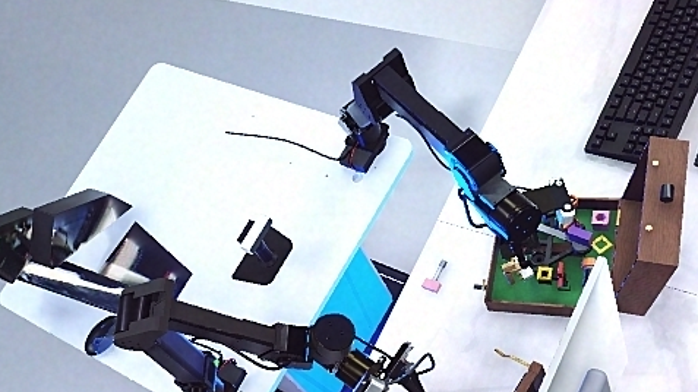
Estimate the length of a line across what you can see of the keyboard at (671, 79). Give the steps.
Real span: about 14.6 cm
Edges: (626, 58), (697, 92)
Span in the image = sqrt((697 - 626)^2 + (92 - 58)^2) = 79 px
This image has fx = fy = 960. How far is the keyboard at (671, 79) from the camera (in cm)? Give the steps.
Distance = focal length * real span / span in the image = 960 * 14.6 / 79 = 177.4 cm
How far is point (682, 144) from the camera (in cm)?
144.4
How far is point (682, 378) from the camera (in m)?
1.515
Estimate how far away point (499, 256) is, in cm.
171.8
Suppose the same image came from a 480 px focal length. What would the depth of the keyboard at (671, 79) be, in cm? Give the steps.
Distance = focal length * real span / span in the image = 480 * 14.6 / 79 = 88.7 cm
